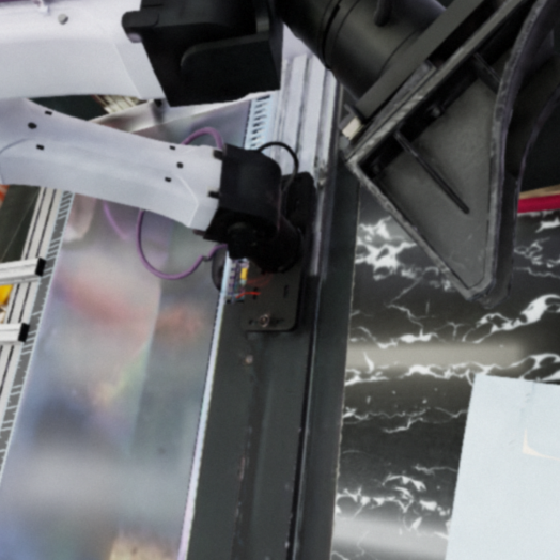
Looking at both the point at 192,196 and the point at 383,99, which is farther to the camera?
the point at 192,196

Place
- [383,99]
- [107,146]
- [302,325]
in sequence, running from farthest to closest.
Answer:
1. [302,325]
2. [107,146]
3. [383,99]

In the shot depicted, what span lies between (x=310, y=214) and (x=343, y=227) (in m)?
0.043

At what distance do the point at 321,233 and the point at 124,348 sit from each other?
311 millimetres

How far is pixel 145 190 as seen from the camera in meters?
0.420

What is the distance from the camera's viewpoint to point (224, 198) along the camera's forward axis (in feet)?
1.398

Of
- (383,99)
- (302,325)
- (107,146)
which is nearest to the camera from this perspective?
(383,99)

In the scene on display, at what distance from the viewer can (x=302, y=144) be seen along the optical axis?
64.3 centimetres

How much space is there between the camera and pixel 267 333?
0.553 m

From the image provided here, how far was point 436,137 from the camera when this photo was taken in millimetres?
220

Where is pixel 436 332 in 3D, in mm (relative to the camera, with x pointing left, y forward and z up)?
(-155, 474, -56)

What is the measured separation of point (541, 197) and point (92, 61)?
402 millimetres

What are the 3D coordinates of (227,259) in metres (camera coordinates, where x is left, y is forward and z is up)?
(0.071, 0.622, 0.023)

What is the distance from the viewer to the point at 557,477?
0.904ft

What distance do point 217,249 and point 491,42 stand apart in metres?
0.465

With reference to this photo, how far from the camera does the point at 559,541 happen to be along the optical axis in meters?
0.264

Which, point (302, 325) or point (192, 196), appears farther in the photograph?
point (302, 325)

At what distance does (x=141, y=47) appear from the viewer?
0.279 metres

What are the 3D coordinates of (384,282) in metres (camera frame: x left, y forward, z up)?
(-0.111, 0.519, -0.006)

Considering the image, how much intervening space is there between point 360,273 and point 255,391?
0.586 ft

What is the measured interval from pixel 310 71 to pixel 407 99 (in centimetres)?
52.1

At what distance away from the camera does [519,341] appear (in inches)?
17.28
